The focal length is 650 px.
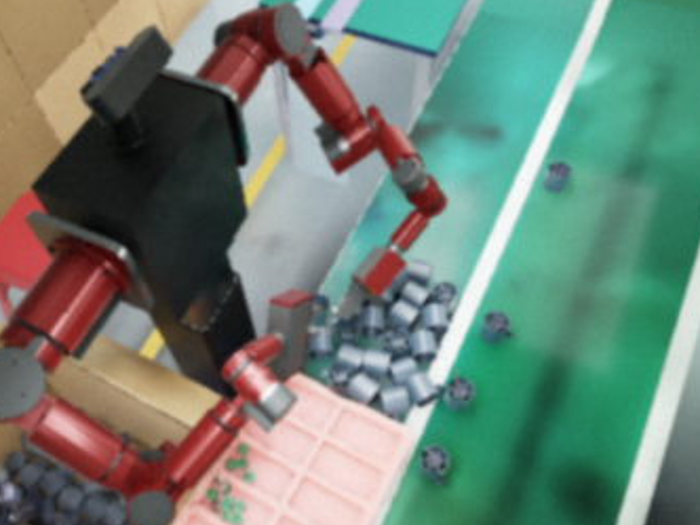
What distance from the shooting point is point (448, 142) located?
1.75m

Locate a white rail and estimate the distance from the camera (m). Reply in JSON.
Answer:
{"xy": [536, 154], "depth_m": 1.711}

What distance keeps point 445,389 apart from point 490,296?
0.890 feet

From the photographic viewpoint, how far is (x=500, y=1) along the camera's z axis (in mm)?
2054

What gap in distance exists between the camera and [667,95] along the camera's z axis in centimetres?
182.7

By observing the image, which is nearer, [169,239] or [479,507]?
[169,239]

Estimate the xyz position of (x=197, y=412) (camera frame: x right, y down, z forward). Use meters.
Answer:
(-0.331, 0.324, 1.362)

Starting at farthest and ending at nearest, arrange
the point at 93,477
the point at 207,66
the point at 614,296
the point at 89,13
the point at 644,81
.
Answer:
the point at 89,13 → the point at 644,81 → the point at 614,296 → the point at 207,66 → the point at 93,477

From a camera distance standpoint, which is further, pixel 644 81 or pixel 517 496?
pixel 644 81

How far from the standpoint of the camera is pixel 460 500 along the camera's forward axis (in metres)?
1.25

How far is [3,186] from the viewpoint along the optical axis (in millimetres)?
2280

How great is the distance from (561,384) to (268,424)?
0.69 meters

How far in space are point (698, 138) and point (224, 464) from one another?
1.42m

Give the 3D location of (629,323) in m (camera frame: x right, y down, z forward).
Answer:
(0.599, 0.135, 1.456)

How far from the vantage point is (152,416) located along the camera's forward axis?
53.26 inches

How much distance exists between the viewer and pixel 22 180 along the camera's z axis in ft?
7.74

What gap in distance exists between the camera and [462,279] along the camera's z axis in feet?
4.98

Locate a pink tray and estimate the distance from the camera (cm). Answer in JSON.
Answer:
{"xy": [325, 460], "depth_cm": 127.0}

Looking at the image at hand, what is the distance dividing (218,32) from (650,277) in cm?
107.8
